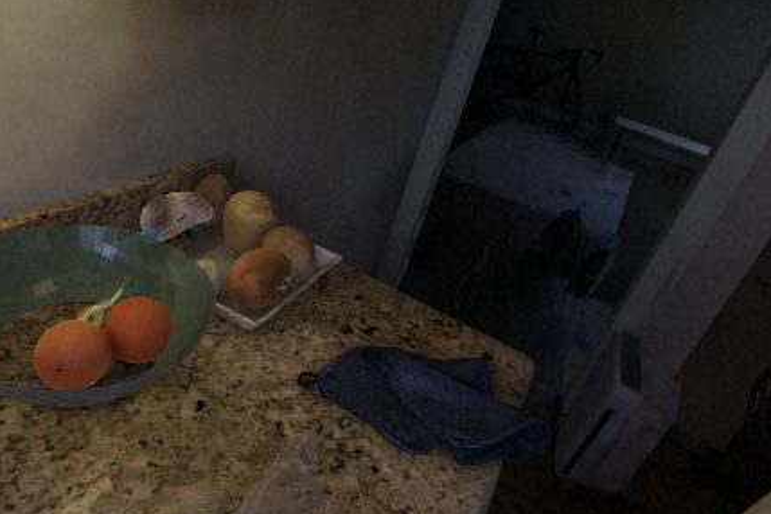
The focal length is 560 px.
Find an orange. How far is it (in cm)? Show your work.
Location: (133, 320)
Edges: (138, 296), (138, 362)
Size in the image = 362 − 296 = 66 px
True size ≈ 7.3 cm
Depth = focal length × true size / size in the image = 560 × 7.3 / 66 = 61.9 cm
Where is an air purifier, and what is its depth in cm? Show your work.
Location: (602, 412)
Edges: (562, 477), (641, 343)
Size in the image = √((641 − 562)² + (477 − 343)²) = 156 px
True size ≈ 54.0 cm
Depth = focal length × true size / size in the image = 560 × 54.0 / 156 = 193.8 cm
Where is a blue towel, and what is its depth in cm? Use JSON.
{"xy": [498, 428], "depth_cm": 70.4}
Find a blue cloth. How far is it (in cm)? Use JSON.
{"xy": [365, 390], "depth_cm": 73.5}
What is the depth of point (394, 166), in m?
2.058
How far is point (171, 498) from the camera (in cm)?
54.8
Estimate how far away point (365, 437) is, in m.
0.679
